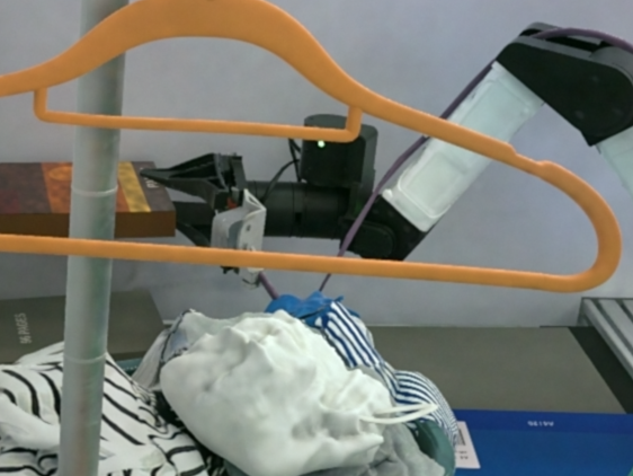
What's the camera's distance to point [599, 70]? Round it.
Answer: 102 cm
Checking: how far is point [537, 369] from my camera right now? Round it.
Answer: 126 cm
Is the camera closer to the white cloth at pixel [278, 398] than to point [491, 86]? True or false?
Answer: True
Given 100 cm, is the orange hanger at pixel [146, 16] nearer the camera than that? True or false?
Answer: True
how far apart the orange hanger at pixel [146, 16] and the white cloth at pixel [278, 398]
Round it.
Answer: 37 cm
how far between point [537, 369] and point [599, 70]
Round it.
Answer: 37 cm
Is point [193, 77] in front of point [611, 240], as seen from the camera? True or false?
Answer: False
